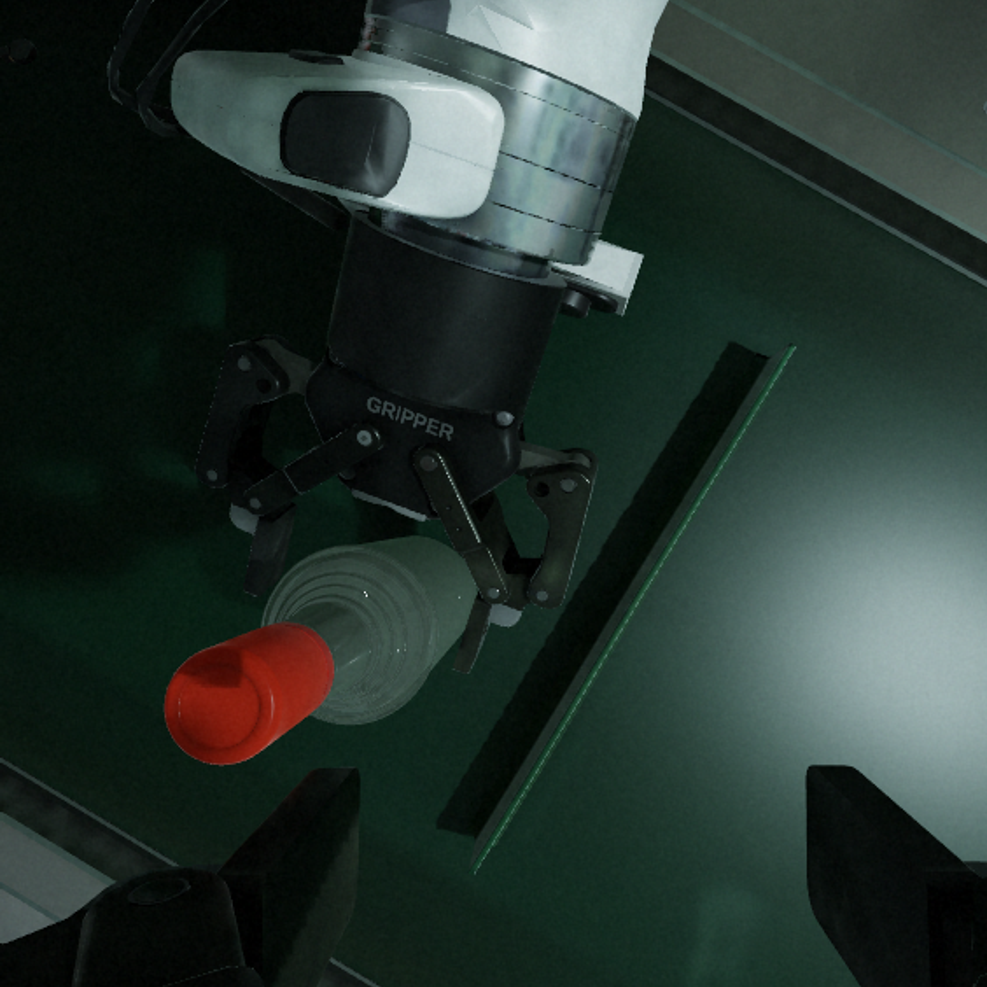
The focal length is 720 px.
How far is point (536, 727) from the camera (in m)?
0.41
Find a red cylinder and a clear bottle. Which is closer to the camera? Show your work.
Red cylinder: pixel (249, 700), depth ≈ 17.5 cm
Clear bottle: pixel (368, 650), depth ≈ 24.9 cm
Comparison: 17.5 < 24.9
Answer: red cylinder
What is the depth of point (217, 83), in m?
0.17
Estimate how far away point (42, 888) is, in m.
0.38
